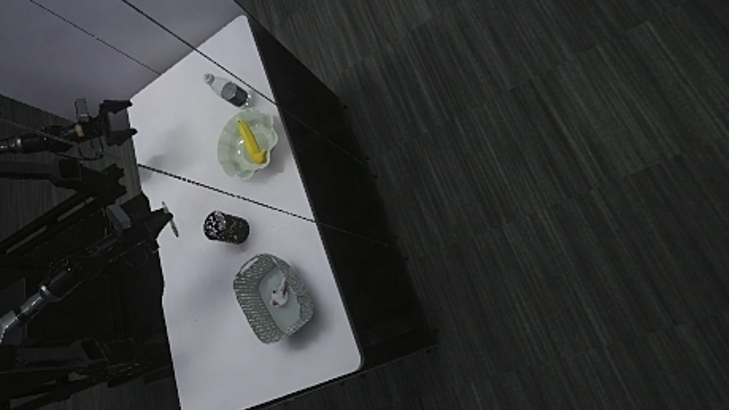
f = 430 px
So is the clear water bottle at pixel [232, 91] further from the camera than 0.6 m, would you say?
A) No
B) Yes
B
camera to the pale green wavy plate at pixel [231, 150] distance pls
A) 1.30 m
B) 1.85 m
A
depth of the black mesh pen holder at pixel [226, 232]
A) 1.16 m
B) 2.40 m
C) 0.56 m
A
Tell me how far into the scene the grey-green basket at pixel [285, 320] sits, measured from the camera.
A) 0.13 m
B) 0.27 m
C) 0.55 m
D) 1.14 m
D
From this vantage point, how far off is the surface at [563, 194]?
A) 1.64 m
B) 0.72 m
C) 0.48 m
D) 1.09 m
A
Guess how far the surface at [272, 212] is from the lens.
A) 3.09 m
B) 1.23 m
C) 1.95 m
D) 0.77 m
B
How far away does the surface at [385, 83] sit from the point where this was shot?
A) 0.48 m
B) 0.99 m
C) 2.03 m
C
